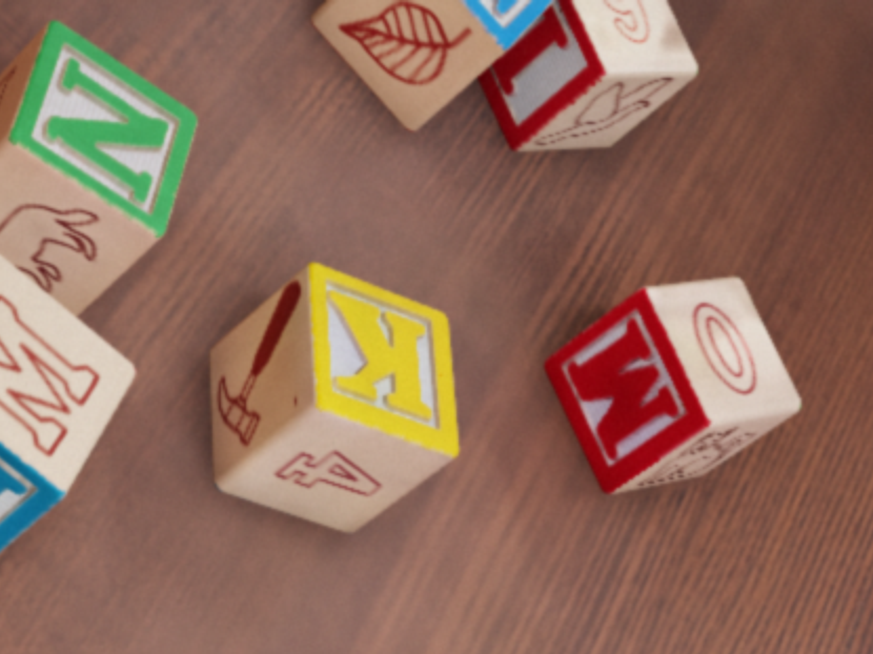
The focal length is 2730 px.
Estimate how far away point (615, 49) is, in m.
0.535
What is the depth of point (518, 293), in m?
0.534
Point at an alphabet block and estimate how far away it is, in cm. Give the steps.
Pixel: (716, 373)
Opposite edges: (572, 429), (768, 334)
Apparent size = √((768 - 572)² + (429 - 334)²) = 218 px
Real size ≈ 4.2 cm
Distance from the camera = focal length · real size / apparent size = 2730 · 4.2 / 218 = 52.6 cm
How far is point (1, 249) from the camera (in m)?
0.442
